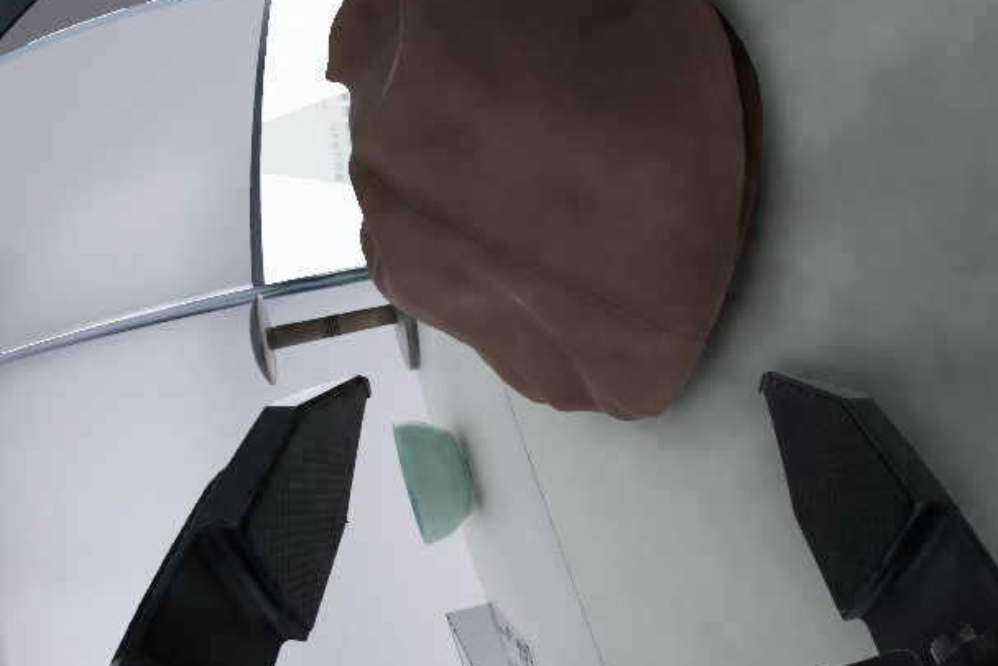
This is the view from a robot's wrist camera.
My fingers vs the green bowl seen at (443, 471): how far apart, left to right? Tell me briefly.
3.4 inches left.
My fingers vs point (431, 20): how far apart, left to right? Tell me briefly.
1.3 inches left.
My fingers vs point (676, 538): how far apart, left to right? Tell me briefly.
1.6 inches right.
